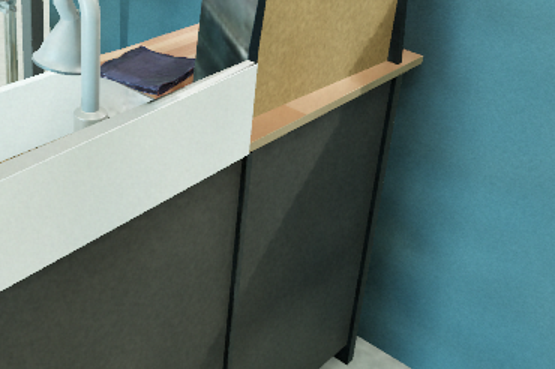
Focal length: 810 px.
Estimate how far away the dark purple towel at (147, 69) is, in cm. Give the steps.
True span ≈ 10.8 cm
Endpoints: (108, 60), (184, 79)
Span in pixels = √((184 - 108)² + (79 - 60)²) = 78 px
Distance from the camera = focal length · true span / span in pixels = 810 · 10.8 / 78 = 112.2 cm
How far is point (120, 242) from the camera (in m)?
0.801
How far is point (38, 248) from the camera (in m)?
0.693
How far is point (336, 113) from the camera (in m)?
1.049
